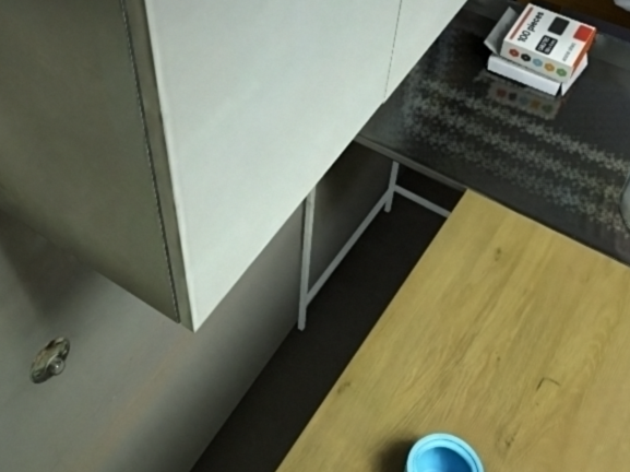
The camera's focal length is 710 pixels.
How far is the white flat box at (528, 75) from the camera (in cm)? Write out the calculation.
Real span ≈ 16.6 cm
Edge pixels: (488, 59), (558, 88)
Span in the image = sqrt((558 - 488)^2 + (88 - 59)^2) = 76 px
Depth = focal length * real span / span in the image = 710 * 16.6 / 76 = 155.1 cm
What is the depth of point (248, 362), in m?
1.935
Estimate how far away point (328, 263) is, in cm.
223.6
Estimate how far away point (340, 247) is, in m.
2.281
